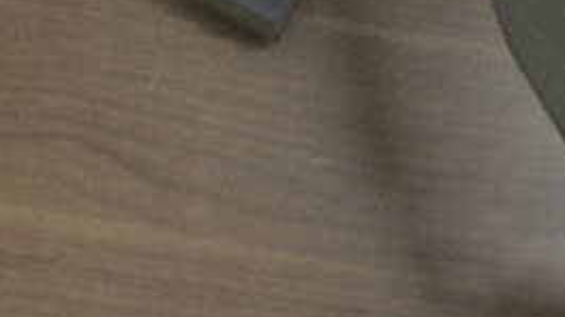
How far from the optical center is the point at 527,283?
2.259ft

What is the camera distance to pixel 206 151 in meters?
0.697

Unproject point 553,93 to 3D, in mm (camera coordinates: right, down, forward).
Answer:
(82, -20, 484)

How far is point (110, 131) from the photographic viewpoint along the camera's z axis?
699 mm

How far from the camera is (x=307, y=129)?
2.287ft

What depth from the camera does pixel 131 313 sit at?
69.2 centimetres

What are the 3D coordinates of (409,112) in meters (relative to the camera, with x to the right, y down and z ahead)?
(0.056, -0.020, 0.696)

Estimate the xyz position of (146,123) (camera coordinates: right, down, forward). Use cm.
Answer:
(-6.2, -1.6, 69.9)

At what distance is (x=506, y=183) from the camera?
0.693 m

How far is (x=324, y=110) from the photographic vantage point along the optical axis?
27.46 inches

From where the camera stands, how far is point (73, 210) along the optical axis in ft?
2.285

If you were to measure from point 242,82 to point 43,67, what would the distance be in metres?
0.091

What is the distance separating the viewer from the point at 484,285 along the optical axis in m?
0.689

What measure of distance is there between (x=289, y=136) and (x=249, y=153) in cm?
2.0
